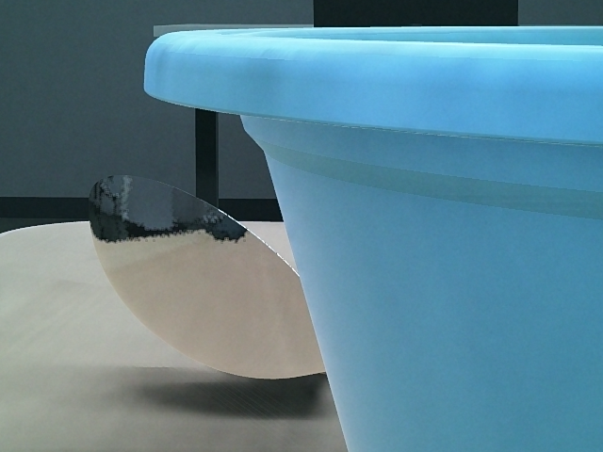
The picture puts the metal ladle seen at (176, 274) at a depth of 13.8 in.
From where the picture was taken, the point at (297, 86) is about 6.0 in away.
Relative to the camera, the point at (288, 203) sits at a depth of 8.0 in.
